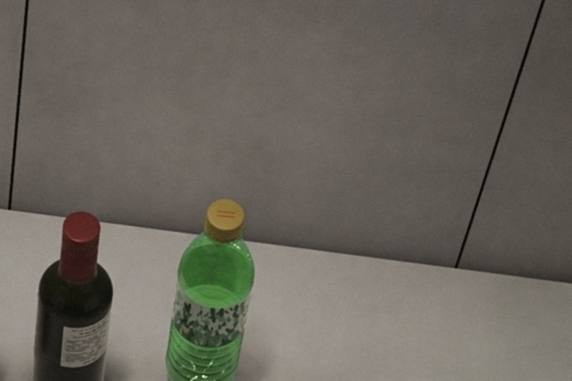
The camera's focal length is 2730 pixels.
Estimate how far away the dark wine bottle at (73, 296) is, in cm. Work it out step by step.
Physical size ≈ 6.0 cm
Edge pixels: (37, 294), (112, 300)
Apparent size = sqrt((112 - 37)^2 + (300 - 294)^2) = 75 px
Distance = focal length * physical size / apparent size = 2730 * 6.0 / 75 = 218.4 cm
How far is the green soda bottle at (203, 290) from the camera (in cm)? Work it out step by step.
Physical size ≈ 6.2 cm
Edge pixels: (175, 286), (251, 297)
Apparent size = sqrt((251 - 175)^2 + (297 - 286)^2) = 77 px
Distance = focal length * physical size / apparent size = 2730 * 6.2 / 77 = 219.8 cm
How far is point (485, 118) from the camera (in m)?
2.25
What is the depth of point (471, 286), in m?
2.41
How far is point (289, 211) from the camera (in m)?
2.38
